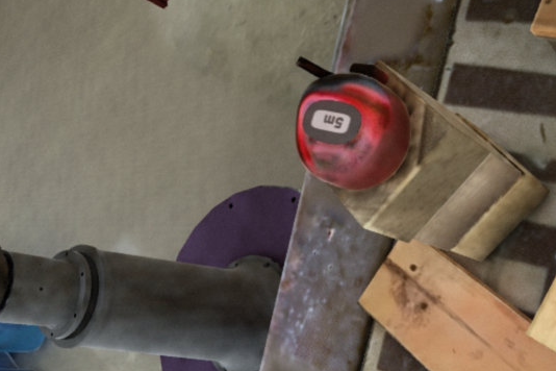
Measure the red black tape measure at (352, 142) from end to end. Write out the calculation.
Real size ≈ 8.6 cm
Edges: (352, 190), (354, 62)
Size in the image = √((354 − 352)² + (190 − 62)²) = 128 px
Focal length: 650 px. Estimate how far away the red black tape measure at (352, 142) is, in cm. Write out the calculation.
Distance from the camera = focal length × real size ÷ size in the image = 650 × 8.6 ÷ 128 = 43.7 cm
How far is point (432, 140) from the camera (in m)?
0.42
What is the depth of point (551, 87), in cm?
57.9
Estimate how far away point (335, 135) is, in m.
0.41
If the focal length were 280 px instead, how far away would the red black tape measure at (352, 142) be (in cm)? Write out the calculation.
Distance from the camera = focal length × real size ÷ size in the image = 280 × 8.6 ÷ 128 = 18.8 cm
